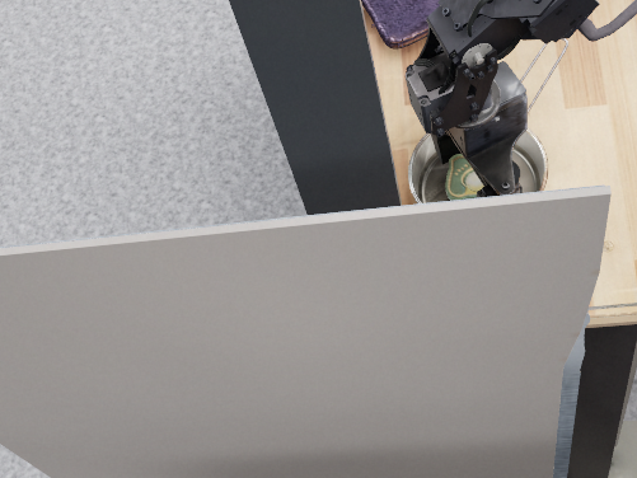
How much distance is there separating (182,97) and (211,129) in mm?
74

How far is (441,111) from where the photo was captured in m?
0.651

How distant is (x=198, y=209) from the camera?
143.0cm

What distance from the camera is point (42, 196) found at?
1.484 meters

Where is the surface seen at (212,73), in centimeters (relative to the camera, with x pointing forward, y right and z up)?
(153.0, -15.0, 23.5)

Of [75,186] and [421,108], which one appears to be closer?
[421,108]

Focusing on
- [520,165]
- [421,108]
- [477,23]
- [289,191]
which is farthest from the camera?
[289,191]

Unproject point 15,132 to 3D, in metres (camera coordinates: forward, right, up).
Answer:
(1.543, -0.438, 0.154)

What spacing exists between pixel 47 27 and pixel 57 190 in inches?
11.55

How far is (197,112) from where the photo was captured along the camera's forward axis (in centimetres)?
150.3

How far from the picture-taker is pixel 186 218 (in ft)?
4.683

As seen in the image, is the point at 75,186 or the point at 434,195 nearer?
the point at 434,195

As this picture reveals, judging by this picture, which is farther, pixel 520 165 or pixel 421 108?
pixel 520 165

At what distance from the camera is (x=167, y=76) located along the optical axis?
5.057 ft

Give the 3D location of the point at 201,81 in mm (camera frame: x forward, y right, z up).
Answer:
(1527, -166, 222)

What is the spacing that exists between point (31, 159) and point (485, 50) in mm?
1027

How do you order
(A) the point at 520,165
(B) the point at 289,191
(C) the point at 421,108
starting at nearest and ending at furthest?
1. (C) the point at 421,108
2. (A) the point at 520,165
3. (B) the point at 289,191

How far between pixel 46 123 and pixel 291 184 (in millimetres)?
388

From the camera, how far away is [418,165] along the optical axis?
79.4 cm

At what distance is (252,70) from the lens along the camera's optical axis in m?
1.520

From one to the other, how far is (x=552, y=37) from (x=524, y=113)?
0.353ft

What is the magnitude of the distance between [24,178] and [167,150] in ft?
0.688

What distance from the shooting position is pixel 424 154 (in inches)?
31.34
